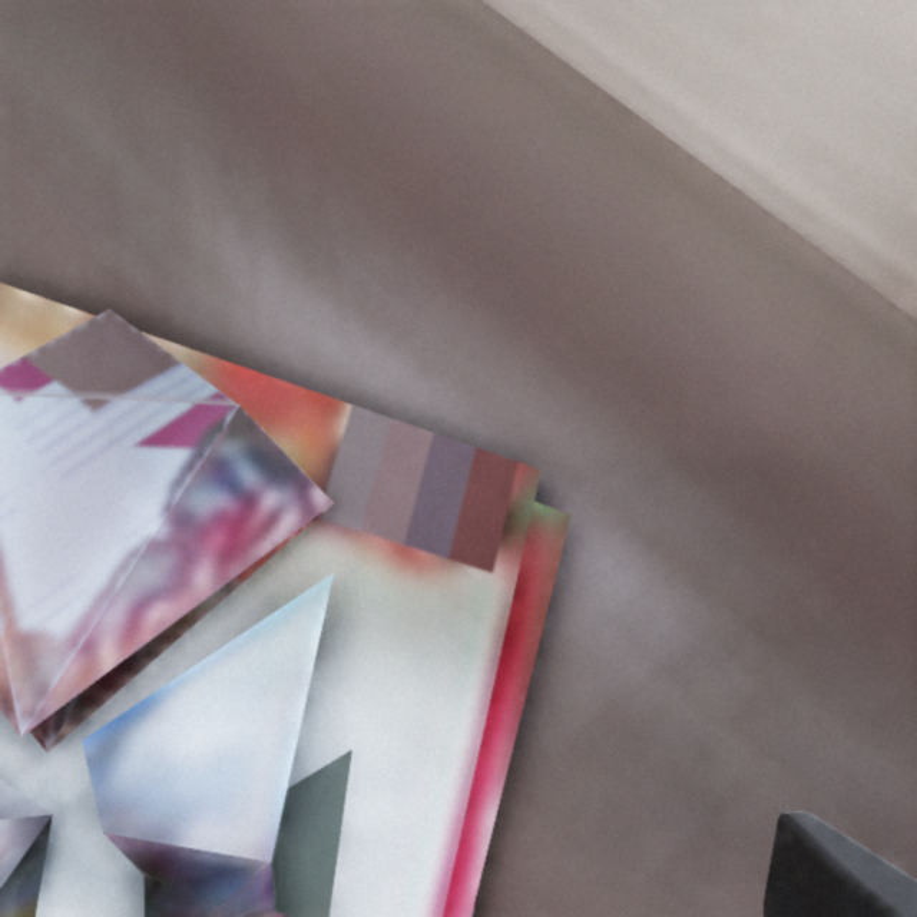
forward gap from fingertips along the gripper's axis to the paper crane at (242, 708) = 7.7 centimetres
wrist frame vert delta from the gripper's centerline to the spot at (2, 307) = up 2.3 centimetres
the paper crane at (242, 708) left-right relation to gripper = left
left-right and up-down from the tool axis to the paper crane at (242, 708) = left 2.6 centimetres; down 3.5 centimetres
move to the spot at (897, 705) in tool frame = right 10.9 centimetres; down 5.6 centimetres; forward 9.9 centimetres
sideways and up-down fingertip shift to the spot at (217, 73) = left 4.1 centimetres; up 6.8 centimetres
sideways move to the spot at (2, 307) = left 8.3 centimetres
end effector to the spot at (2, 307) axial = 14.6 centimetres
